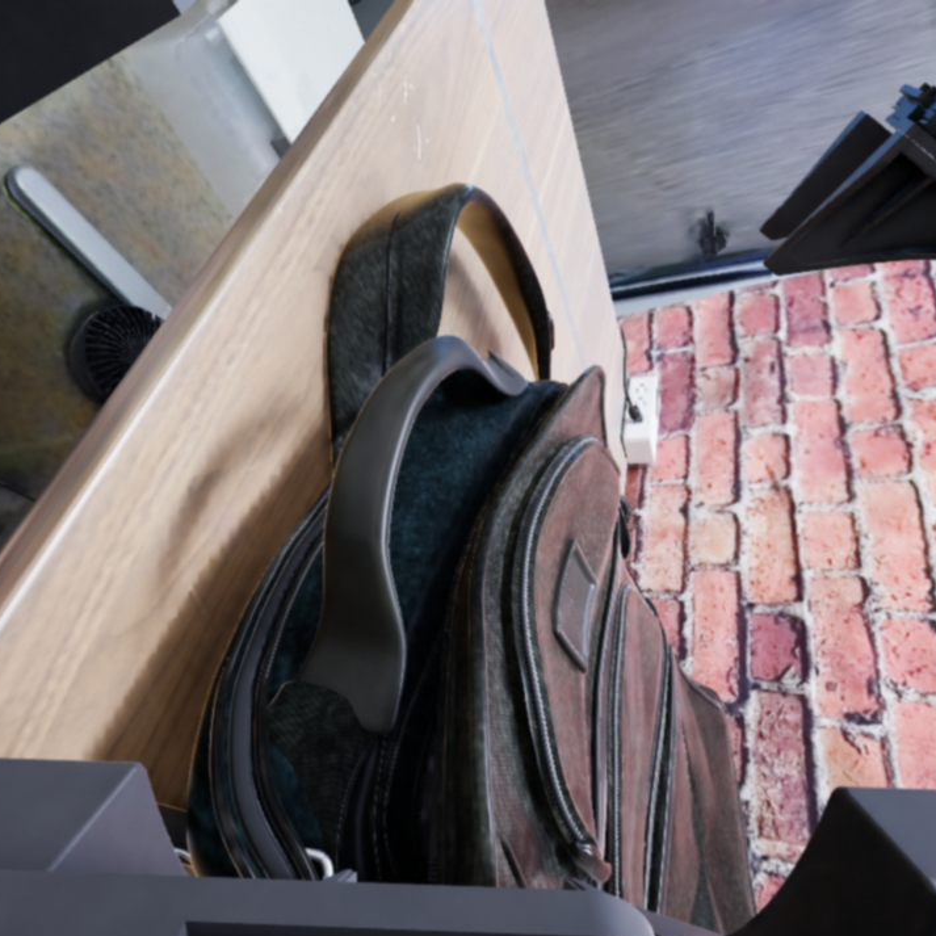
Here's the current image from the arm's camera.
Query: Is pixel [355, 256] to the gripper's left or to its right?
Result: Left.
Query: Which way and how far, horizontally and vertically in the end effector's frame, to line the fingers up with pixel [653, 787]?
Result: 4.6 inches right, then 5.2 inches down.
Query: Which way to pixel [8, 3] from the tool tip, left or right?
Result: Left.
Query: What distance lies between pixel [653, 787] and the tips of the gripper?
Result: About 10.0 inches.
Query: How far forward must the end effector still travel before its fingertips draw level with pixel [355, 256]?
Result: About 8.3 inches.
